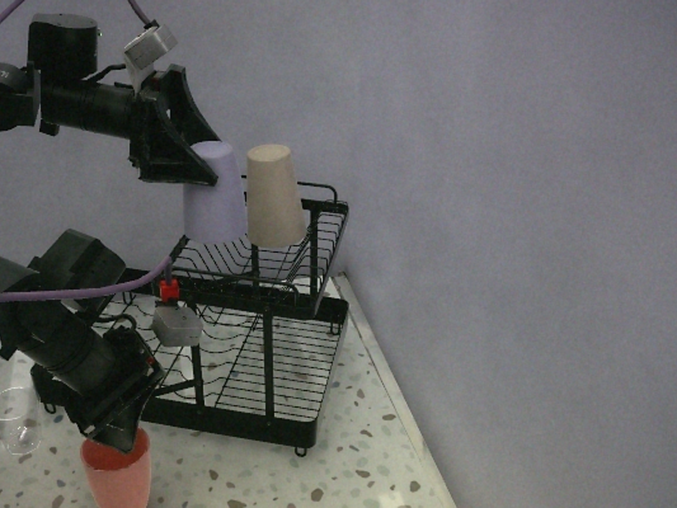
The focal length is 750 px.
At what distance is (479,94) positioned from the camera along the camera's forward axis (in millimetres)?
807

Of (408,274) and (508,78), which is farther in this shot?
(408,274)

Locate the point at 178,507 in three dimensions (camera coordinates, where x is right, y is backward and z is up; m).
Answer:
(-0.200, -0.937, -0.316)

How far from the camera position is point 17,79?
83.1cm

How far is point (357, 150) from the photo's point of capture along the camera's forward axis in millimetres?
1288

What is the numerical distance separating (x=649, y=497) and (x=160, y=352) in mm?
767

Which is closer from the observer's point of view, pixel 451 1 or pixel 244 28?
pixel 451 1

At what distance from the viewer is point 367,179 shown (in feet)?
4.08

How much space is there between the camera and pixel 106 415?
0.76m

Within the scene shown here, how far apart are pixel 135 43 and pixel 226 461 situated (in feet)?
1.80

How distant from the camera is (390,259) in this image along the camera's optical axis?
116.3 cm

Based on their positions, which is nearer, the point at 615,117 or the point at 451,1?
the point at 615,117

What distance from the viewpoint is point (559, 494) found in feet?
2.35

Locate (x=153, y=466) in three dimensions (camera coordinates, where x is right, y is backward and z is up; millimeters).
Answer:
(-245, -991, -281)

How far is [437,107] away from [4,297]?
551 mm

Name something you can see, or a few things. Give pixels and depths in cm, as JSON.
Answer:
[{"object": "black dish rack", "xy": [201, 290], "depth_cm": 125.0}, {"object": "beige cup", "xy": [271, 193], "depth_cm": 102.9}, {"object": "purple cup", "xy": [207, 207], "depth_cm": 87.2}, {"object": "clear cup", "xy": [18, 421], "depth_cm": 95.8}]

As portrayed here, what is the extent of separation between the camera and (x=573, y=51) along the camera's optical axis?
0.63m

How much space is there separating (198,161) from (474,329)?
0.37m
